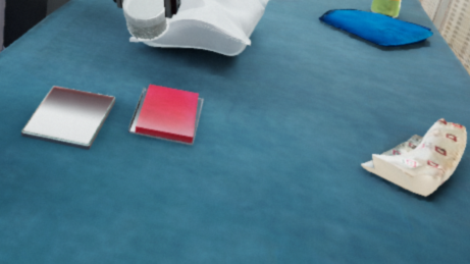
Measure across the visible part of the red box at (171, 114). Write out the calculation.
Actual span ~ 7.9 cm
Edges: (135, 107), (198, 120)
Span in the image = sqrt((198 - 135)**2 + (120 - 107)**2) = 64 px
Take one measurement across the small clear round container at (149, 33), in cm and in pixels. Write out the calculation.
Actual span ~ 4.7 cm
Edges: (128, 31), (168, 28)
Span in the image = sqrt((168 - 128)**2 + (31 - 28)**2) = 40 px
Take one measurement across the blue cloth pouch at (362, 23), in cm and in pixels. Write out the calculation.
Actual span ~ 19.1 cm
Edges: (325, 12), (422, 41)
Span in the image = sqrt((422 - 325)**2 + (41 - 12)**2) = 101 px
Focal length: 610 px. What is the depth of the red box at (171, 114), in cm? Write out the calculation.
Depth = focal length * actual span / span in the image = 610 * 7.9 / 64 = 75.3 cm
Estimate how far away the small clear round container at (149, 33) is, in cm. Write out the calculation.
Depth = focal length * actual span / span in the image = 610 * 4.7 / 40 = 71.7 cm
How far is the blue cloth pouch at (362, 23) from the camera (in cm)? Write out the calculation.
Depth = focal length * actual span / span in the image = 610 * 19.1 / 101 = 115.4 cm
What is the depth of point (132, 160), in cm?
64.1
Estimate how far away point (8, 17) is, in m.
1.265
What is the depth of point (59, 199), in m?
0.561
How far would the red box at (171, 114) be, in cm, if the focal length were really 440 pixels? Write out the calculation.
Depth = focal length * actual span / span in the image = 440 * 7.9 / 64 = 54.3 cm
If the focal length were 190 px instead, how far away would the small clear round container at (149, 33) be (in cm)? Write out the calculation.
Depth = focal length * actual span / span in the image = 190 * 4.7 / 40 = 22.3 cm
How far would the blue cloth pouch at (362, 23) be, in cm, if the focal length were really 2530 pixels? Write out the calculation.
Depth = focal length * actual span / span in the image = 2530 * 19.1 / 101 = 478.4 cm
